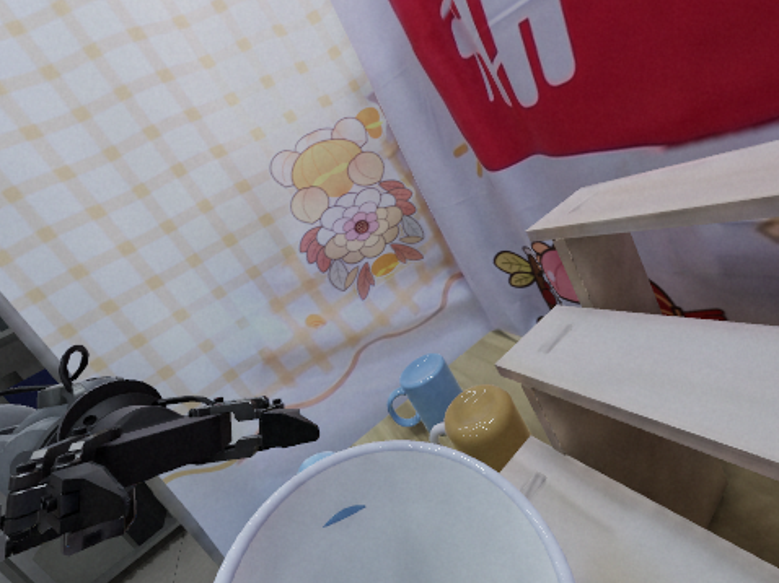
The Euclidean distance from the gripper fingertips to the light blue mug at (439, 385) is 41.6 cm.
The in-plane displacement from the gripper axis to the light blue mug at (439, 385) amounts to 4.0 cm right and 13.7 cm down.
